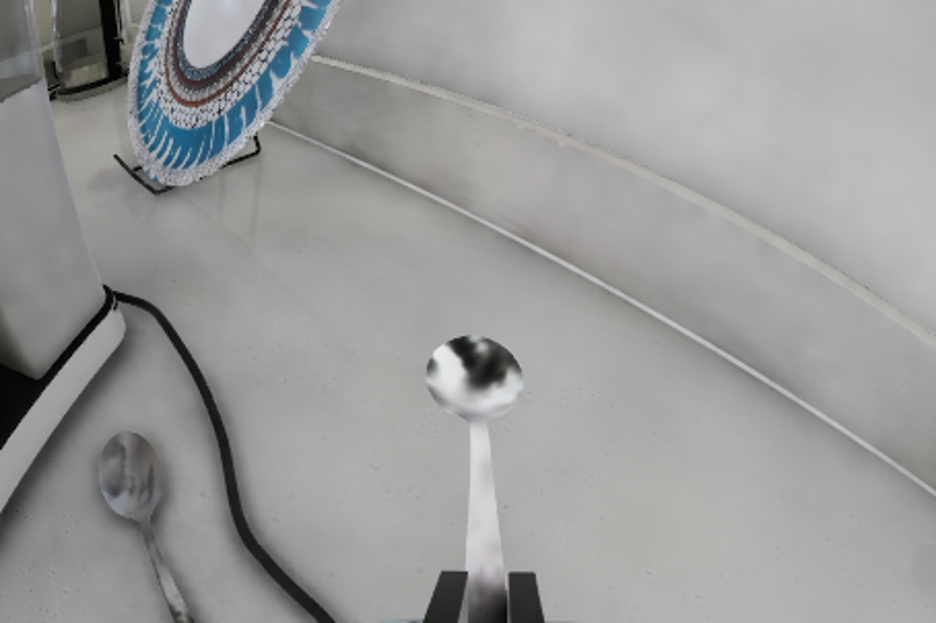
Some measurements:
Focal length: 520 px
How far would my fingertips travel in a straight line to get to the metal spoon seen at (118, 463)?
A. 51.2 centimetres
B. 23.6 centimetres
B
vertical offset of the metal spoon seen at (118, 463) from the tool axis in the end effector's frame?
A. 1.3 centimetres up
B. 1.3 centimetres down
A
